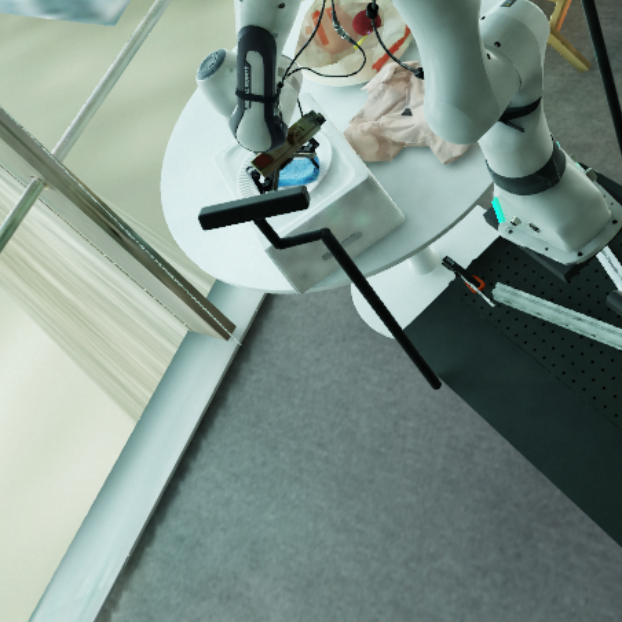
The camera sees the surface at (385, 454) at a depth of 7.9 ft.
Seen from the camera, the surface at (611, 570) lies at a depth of 6.6 ft.
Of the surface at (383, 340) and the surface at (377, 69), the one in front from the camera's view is the surface at (377, 69).
